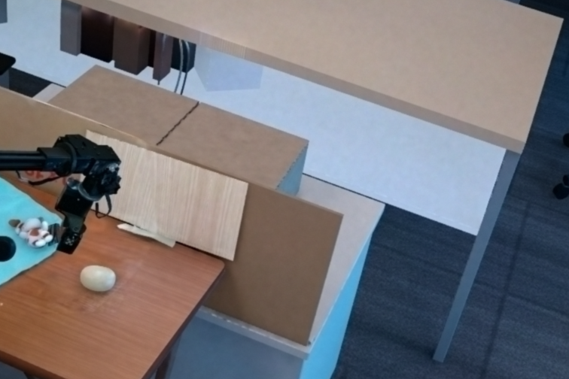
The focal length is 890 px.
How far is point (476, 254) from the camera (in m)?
2.178
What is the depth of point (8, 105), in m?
1.563
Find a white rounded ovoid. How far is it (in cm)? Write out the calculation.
Pixel: (100, 280)
Opposite edges: (80, 278), (114, 278)
Apparent span = 114 − 80 = 34 px
Physical span ≈ 5.3 cm
Distance from the camera = focal length × physical span / apparent span = 890 × 5.3 / 34 = 138.7 cm
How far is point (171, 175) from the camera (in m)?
1.513
